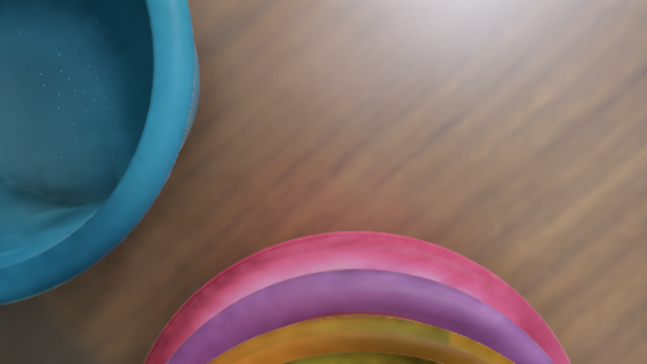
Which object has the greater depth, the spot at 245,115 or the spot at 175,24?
The spot at 245,115, by depth.
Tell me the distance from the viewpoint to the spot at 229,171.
Its depth is about 0.131 meters.
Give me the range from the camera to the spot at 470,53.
0.127 meters or so.
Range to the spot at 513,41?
I'd say 0.126 meters.
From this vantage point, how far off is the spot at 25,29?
0.127 meters or so.
